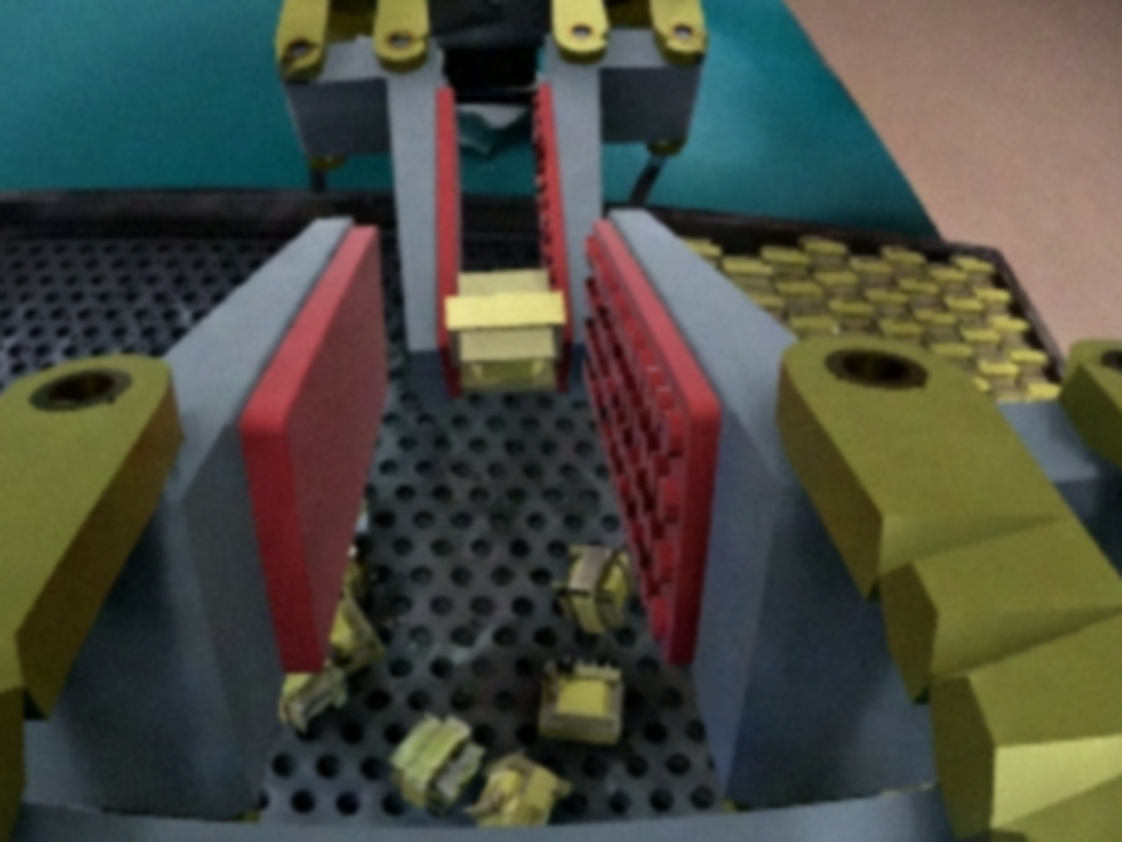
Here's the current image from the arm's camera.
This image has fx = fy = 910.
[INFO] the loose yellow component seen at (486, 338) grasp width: 1.8 centimetres
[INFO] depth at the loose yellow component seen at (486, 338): 13.6 centimetres
